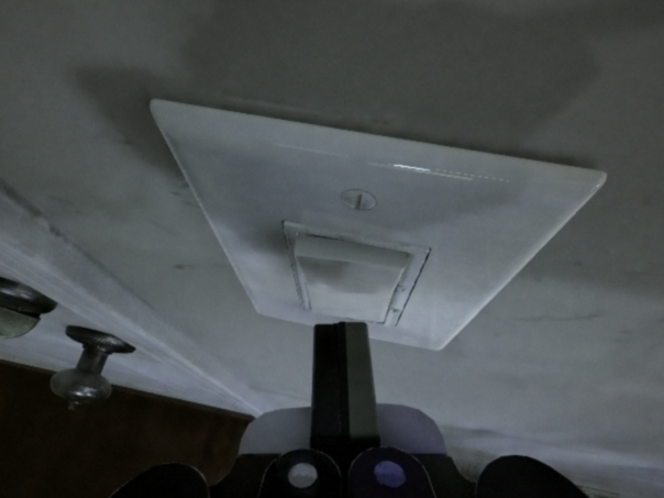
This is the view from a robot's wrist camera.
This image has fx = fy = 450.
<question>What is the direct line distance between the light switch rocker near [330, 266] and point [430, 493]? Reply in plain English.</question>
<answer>Just about 5.5 centimetres.</answer>
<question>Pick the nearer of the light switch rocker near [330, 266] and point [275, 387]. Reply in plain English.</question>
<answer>The light switch rocker near [330, 266] is closer.</answer>
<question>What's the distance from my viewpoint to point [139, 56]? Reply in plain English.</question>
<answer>That's 7.5 centimetres.</answer>
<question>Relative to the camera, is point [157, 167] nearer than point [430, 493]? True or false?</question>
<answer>False.</answer>
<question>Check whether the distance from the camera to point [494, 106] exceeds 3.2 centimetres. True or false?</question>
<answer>True.</answer>
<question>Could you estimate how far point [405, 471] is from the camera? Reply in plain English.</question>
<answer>7.0 centimetres.</answer>
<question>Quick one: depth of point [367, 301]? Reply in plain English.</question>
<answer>13.9 centimetres.</answer>
